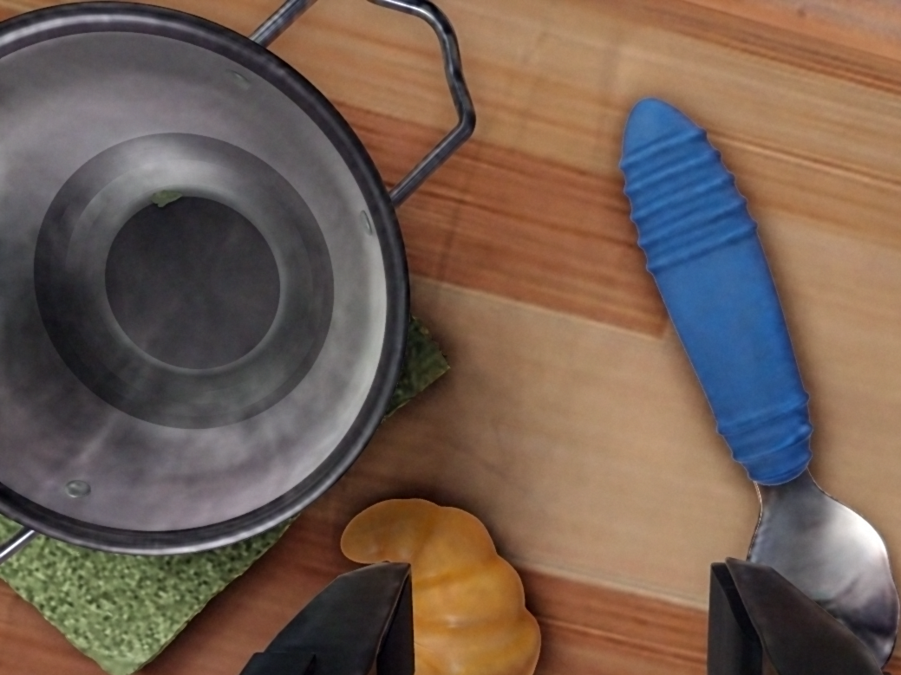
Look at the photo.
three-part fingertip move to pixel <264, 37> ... Left by 4.9 cm, up by 9.9 cm, forward by 1.4 cm.
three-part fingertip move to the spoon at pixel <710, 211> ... Right by 3.1 cm, up by 7.0 cm, forward by 3.6 cm.
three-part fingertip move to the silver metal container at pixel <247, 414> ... Left by 6.4 cm, up by 2.8 cm, forward by 3.6 cm.
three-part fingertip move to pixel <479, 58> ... Left by 1.6 cm, up by 10.0 cm, forward by 5.2 cm.
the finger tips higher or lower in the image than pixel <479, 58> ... Lower.
